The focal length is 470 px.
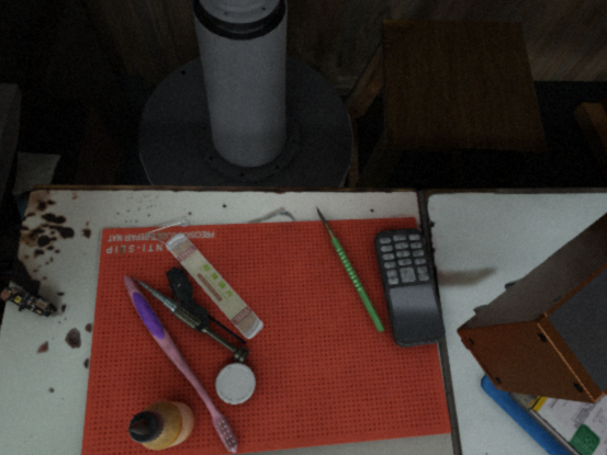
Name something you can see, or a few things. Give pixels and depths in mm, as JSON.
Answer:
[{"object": "green craft knife", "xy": [338, 246], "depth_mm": 446}, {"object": "wooden stool", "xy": [470, 105], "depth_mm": 1012}, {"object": "small circuit board", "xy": [25, 298], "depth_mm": 416}, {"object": "orange bottle", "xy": [172, 428], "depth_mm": 322}, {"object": "red anti-slip mat", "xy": [300, 292], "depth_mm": 434}, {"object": "dark grey keypad phone", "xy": [408, 249], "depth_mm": 443}]

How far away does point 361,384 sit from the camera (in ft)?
1.340

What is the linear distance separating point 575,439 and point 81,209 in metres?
0.486

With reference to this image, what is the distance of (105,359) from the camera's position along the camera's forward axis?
1.322 ft

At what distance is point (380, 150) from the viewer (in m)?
1.057

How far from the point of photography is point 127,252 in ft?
1.435

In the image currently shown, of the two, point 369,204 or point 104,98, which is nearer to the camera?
point 369,204

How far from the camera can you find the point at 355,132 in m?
1.497

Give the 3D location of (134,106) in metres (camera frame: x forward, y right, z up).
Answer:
(1.592, -0.565, 0.405)

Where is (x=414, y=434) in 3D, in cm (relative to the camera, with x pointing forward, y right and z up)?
(39.6, 9.4, -17.5)

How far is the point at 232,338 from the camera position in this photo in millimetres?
416

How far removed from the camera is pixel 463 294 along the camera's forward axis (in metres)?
0.446

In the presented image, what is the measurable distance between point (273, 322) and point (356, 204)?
144 millimetres

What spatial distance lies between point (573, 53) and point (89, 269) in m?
1.775

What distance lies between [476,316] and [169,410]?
0.702ft

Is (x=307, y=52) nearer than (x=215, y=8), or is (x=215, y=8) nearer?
(x=215, y=8)

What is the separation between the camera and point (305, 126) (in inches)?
47.83

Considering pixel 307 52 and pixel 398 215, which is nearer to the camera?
pixel 398 215
